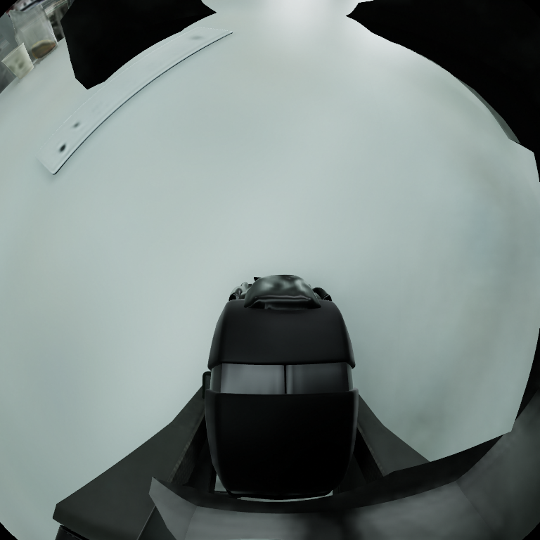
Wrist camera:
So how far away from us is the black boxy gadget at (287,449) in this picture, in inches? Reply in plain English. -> Along the camera's viewing axis, the black boxy gadget at (287,449) is 2.0in out.
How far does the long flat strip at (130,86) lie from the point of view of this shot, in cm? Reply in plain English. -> The long flat strip at (130,86) has a depth from the camera of 20.5cm.
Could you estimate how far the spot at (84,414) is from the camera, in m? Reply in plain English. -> From the viewpoint of this photo, the spot at (84,414) is 0.124m away.
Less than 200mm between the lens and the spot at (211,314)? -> Yes.
